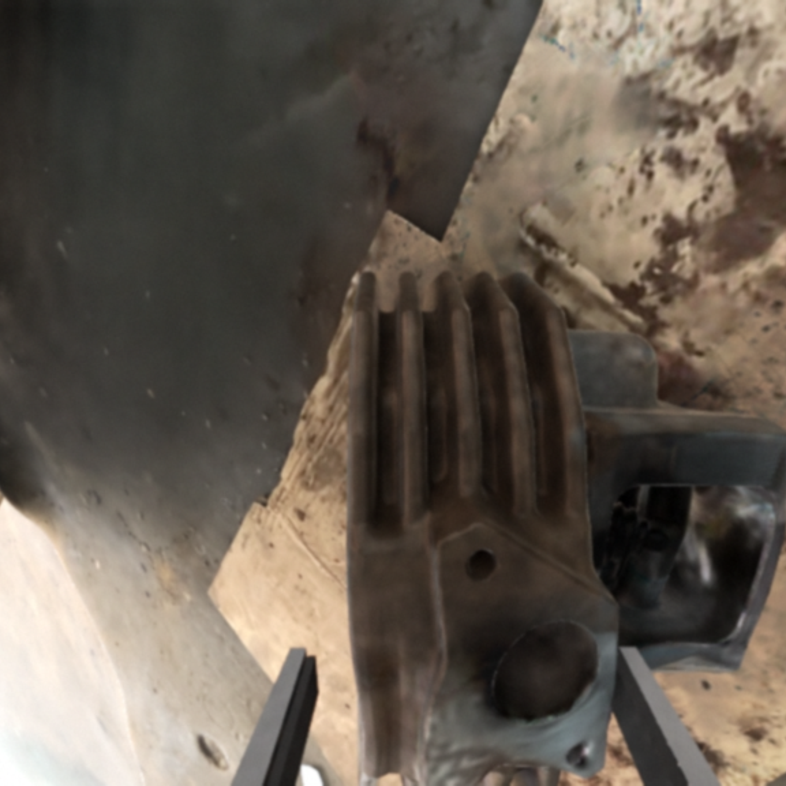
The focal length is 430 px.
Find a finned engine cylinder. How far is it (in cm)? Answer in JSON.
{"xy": [474, 592], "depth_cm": 9.0}
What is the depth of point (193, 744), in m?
0.641
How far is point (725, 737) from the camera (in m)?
0.246
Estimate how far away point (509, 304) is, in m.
0.118
